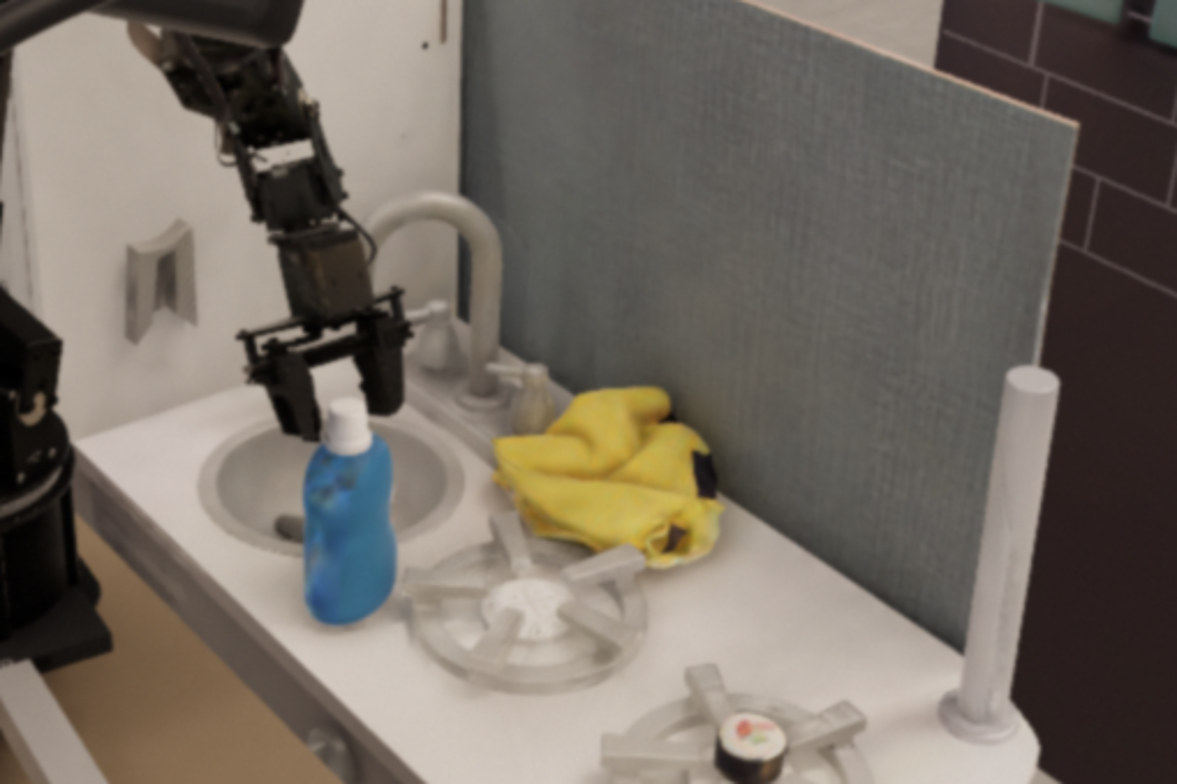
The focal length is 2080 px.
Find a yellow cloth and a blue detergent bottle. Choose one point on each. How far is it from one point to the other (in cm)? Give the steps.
Yellow cloth: pixel (560, 489), depth ≈ 120.5 cm
Blue detergent bottle: pixel (366, 544), depth ≈ 111.5 cm
Difference in the image plane ≈ 11.1 cm
Depth difference = 120.5 - 111.5 = 9.0 cm
Distance = sqrt(difference in the image plane^2 + depth difference^2) = sqrt(11.1^2 + 9.0^2) = 14.3 cm
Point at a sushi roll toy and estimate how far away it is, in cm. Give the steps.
Position in the image: (748, 766)
Edges: (714, 751), (786, 751)
Apparent size = 786 - 714 = 72 px
Real size ≈ 3.4 cm
Depth = focal length * real size / apparent size = 2080 * 3.4 / 72 = 98.2 cm
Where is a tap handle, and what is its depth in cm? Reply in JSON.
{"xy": [528, 403], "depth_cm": 127.1}
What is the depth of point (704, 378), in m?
1.244
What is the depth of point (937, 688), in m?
1.102
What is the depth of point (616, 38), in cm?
122.3
